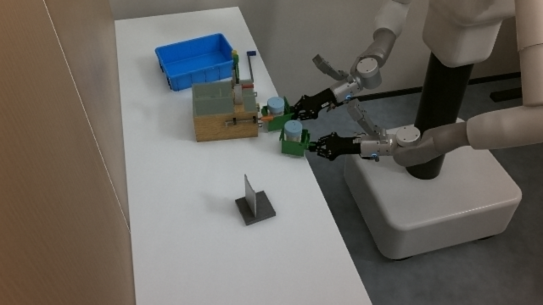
**From the camera, how far is the green bin at (x=288, y=146)? Use inches.**
51.3

**What depth does the camera see the stand at (x=260, y=203) at? Use inches.**
47.4

**Report the depth value at the spot at pixel (x=48, y=133). Use inches.**
23.7

**For this image, determine the depth of the spot at pixel (x=325, y=267). Use inches.**
43.0

**Work out how far the stand at (x=260, y=203) is from the green bin at (x=288, y=146). Use inches.**
7.5

**what depth is the spot at pixel (x=7, y=32) at
Use inches.**
20.2

**How far off is the spot at pixel (x=355, y=291) from whoever took this picture? Use inches.**
41.5

**Find the depth of the spot at pixel (x=114, y=126). Use inches.**
49.5

